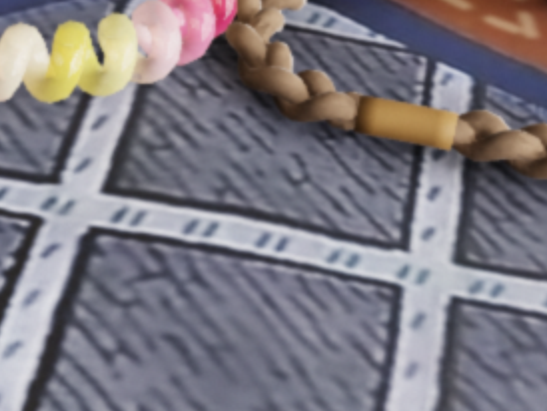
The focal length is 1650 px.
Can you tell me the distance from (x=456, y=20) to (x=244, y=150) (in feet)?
0.138

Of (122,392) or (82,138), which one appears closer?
(122,392)

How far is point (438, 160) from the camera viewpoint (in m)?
0.197

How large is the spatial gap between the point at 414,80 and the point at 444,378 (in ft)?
0.164

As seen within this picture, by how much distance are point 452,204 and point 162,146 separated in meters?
0.034

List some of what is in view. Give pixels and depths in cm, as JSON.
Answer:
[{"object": "braided hair tie", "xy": [478, 128], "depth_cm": 19.4}]

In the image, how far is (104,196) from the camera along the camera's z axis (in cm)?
18.4

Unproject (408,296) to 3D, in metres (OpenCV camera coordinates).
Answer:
(0.014, 0.010, 0.178)

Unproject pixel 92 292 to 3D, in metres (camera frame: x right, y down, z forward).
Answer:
(-0.019, 0.009, 0.173)

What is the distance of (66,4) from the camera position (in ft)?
0.685

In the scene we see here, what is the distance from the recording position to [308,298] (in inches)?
6.91

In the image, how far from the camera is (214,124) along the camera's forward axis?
7.64 inches

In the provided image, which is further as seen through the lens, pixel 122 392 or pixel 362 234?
pixel 362 234

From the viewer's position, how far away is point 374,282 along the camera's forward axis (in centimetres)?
17.9

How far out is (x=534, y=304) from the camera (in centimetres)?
18.0

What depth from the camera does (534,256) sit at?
0.611 feet
